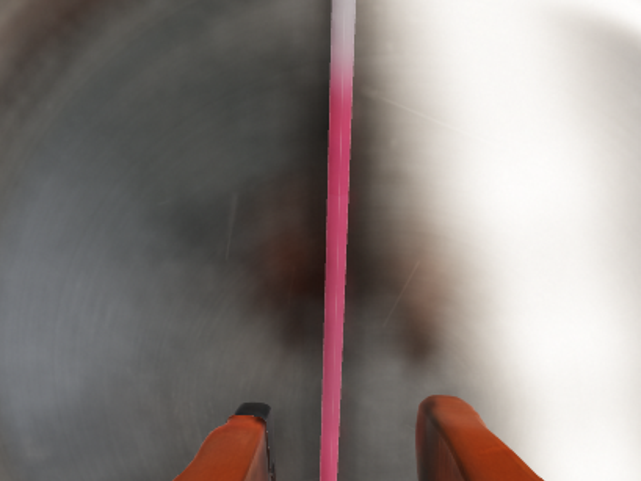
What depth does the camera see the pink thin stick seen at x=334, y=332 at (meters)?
0.138 meters, roughly.
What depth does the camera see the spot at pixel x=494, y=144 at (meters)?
0.131 meters, roughly.
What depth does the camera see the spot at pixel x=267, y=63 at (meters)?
0.130 meters, roughly.
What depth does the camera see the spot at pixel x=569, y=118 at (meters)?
0.129 meters, roughly.
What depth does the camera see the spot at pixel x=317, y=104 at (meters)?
0.132 meters, roughly.
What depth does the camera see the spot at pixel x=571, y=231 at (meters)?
0.135 meters, roughly.
